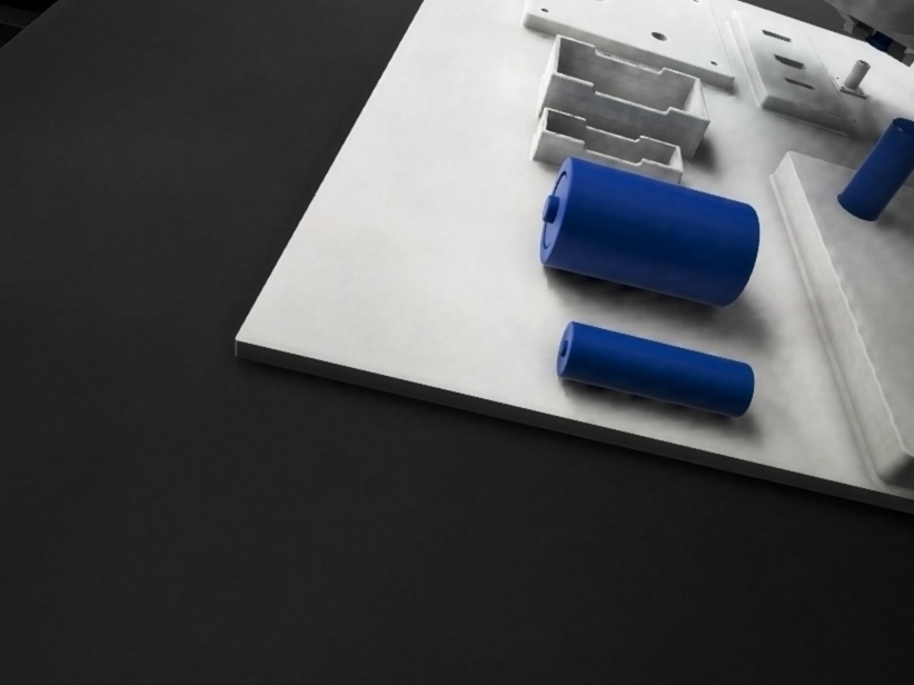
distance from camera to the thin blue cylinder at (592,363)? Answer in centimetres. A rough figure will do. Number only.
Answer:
17
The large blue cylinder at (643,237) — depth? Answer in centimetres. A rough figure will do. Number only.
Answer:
19
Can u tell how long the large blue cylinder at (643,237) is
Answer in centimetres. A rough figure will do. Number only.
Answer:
6
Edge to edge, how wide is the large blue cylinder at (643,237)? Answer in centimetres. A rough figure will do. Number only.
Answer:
3
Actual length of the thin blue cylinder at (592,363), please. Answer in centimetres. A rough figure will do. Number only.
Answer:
5
